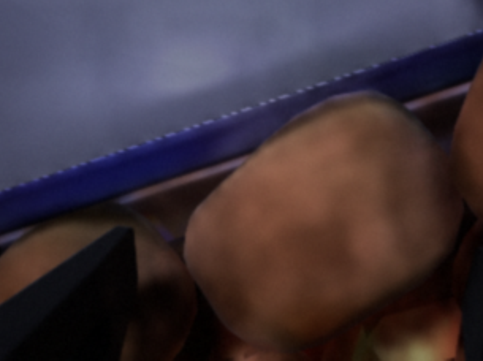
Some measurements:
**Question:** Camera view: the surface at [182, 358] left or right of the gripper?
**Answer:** Left.

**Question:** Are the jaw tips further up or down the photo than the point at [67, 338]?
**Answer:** Up.

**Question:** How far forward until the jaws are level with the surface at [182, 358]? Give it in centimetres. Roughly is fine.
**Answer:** 1 cm.

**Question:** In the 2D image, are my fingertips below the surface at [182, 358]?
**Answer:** No.

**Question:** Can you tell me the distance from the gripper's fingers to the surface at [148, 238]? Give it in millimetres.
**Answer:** 34 mm.

